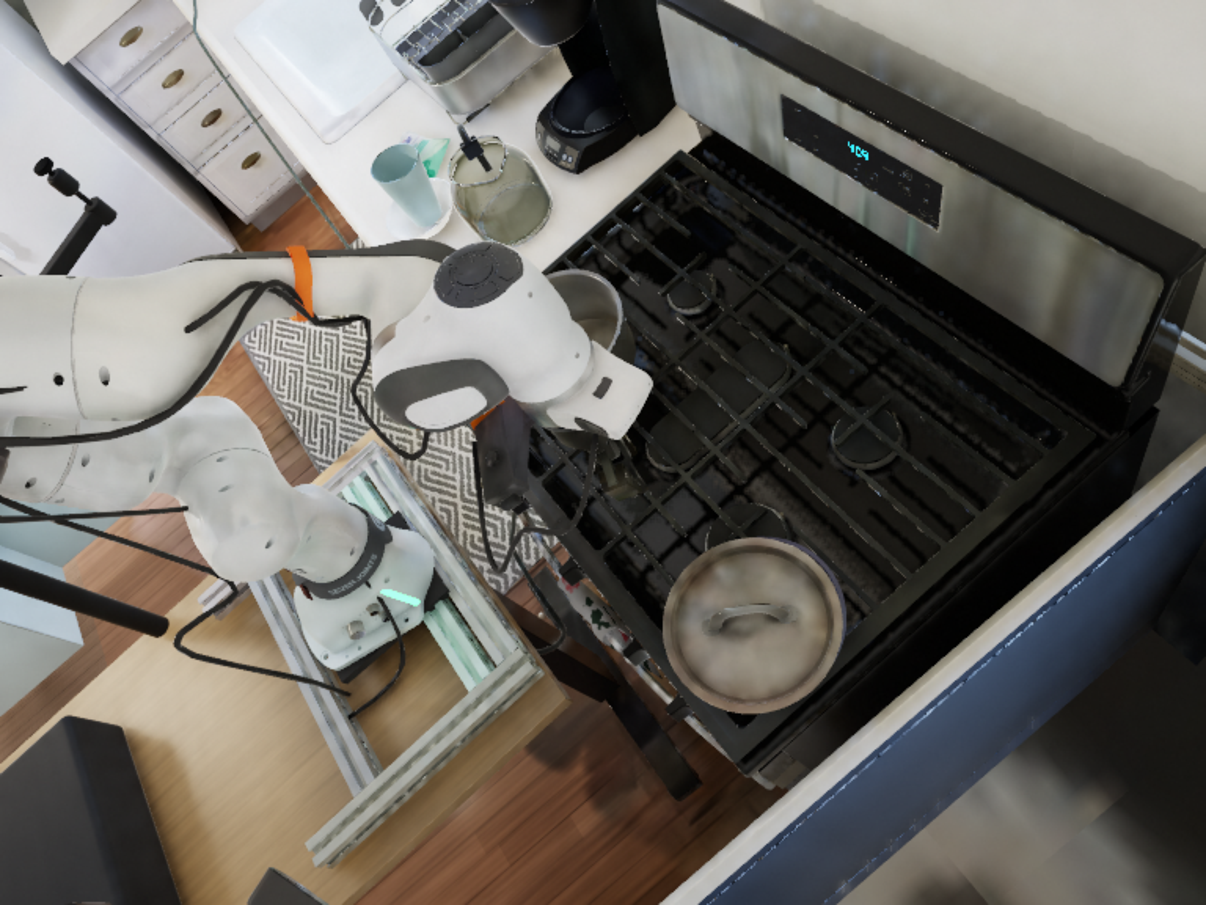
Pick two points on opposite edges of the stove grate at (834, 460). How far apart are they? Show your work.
True span ≈ 53.0 cm
Endpoints: (637, 640), (964, 344)
Apparent span = sqrt((964 - 637)^2 + (640 - 344)^2) = 441 px
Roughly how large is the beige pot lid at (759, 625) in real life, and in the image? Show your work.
True span ≈ 19.2 cm
Endpoints: (662, 625), (843, 625)
Apparent span = 843 - 662 = 181 px
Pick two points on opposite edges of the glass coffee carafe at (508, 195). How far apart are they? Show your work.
True span ≈ 17.6 cm
Endpoints: (447, 174), (551, 210)
Apparent span = sqrt((551 - 447)^2 + (210 - 174)^2) = 110 px
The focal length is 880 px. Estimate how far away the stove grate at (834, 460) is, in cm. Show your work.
Depth = focal length * true span / apparent span = 880 * 53.0 / 441 = 105.8 cm
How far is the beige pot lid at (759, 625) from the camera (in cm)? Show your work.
Depth = focal length * true span / apparent span = 880 * 19.2 / 181 = 93.3 cm
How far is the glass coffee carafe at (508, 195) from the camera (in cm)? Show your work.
Depth = focal length * true span / apparent span = 880 * 17.6 / 110 = 140.8 cm
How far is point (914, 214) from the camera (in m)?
0.995
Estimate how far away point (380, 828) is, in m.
1.167
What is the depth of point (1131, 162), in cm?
86.3
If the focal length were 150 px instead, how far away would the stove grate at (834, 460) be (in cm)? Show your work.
Depth = focal length * true span / apparent span = 150 * 53.0 / 441 = 18.0 cm
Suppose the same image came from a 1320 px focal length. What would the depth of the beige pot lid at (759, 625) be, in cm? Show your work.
Depth = focal length * true span / apparent span = 1320 * 19.2 / 181 = 140.0 cm
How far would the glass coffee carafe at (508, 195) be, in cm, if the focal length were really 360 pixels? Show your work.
Depth = focal length * true span / apparent span = 360 * 17.6 / 110 = 57.6 cm
